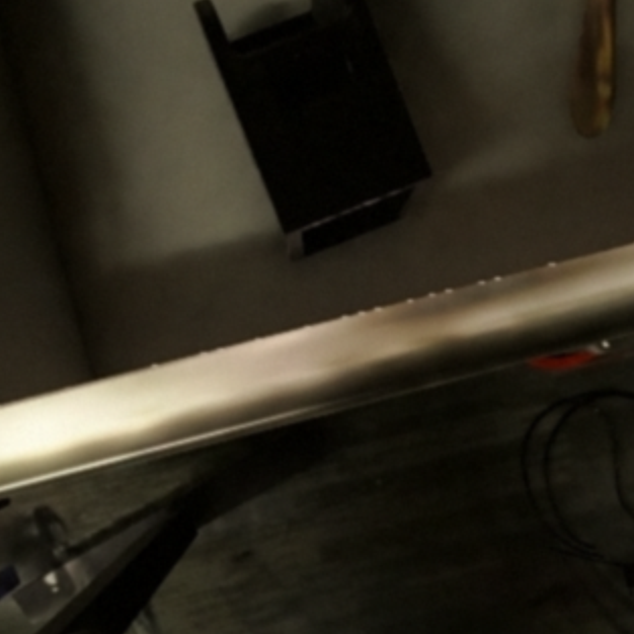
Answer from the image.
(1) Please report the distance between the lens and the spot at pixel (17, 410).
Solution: I'd say 97 mm.
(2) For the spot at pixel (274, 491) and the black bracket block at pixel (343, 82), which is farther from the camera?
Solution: The spot at pixel (274, 491), it's more distant.
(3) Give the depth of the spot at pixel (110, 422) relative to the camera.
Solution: That's 97 mm.
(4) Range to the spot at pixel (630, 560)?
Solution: Around 907 mm.
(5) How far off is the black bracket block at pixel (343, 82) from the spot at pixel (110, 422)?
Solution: 130 mm
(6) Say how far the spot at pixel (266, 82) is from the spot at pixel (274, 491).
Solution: About 905 mm apart.
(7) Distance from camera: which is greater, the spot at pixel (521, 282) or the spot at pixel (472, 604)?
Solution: The farther one is the spot at pixel (472, 604).
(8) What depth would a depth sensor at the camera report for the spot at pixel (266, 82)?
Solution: Its depth is about 138 mm.
